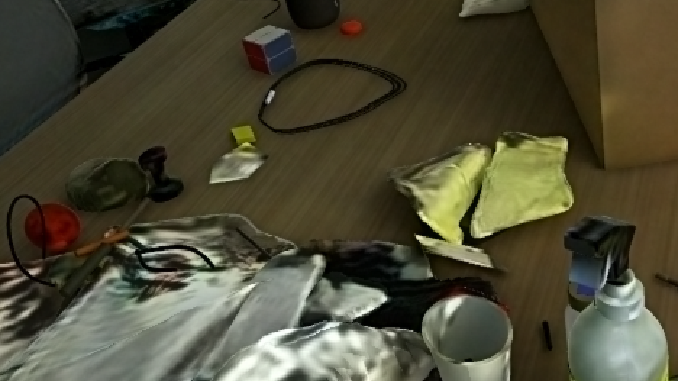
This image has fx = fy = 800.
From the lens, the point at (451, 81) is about 111.5 cm away.
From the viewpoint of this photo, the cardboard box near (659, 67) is 79.7 cm away.
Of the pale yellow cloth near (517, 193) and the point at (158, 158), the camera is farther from the point at (158, 158).
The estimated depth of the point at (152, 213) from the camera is 101.6 cm.
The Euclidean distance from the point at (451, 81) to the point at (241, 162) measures 31.5 cm.
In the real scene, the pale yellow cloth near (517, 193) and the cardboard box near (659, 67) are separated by 19.7 cm, point to point.
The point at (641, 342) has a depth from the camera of 51.9 cm.
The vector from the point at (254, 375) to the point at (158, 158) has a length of 44.8 cm.
